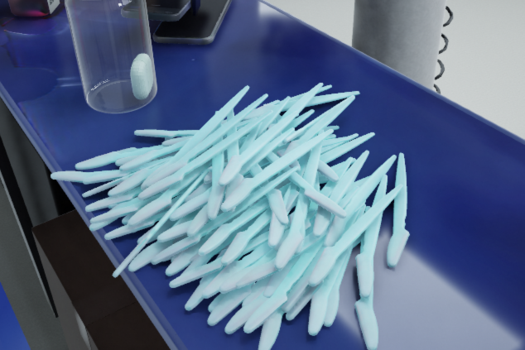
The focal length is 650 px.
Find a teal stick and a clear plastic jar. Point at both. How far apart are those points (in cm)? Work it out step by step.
Teal stick: pixel (165, 185), depth ≈ 57.1 cm
Clear plastic jar: pixel (119, 29), depth ≈ 66.0 cm
Gap across the image ≈ 16.3 cm
Depth gap = 66.0 - 57.1 = 8.9 cm
Total distance = sqrt(gap across the image^2 + depth gap^2) = sqrt(16.3^2 + 8.9^2) = 18.6 cm
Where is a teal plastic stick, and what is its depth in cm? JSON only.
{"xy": [236, 224], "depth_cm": 53.0}
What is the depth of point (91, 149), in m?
0.668
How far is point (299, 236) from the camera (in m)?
0.517
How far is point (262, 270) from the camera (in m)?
0.495
